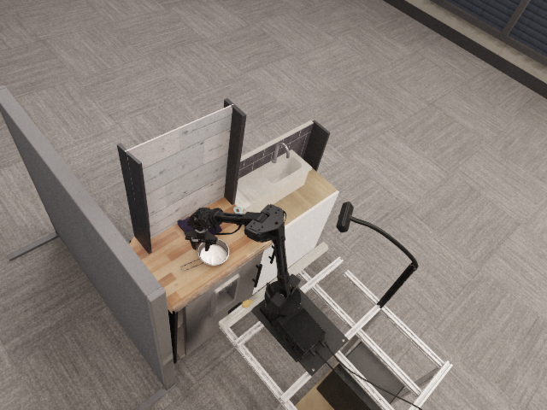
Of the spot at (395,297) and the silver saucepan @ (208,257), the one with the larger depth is the spot at (395,297).
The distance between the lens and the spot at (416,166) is 265 cm.
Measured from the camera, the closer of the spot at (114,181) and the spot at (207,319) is the spot at (207,319).
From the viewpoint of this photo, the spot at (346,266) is 210 cm away.
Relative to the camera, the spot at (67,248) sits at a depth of 192 cm.
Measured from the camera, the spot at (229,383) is 167 cm away.
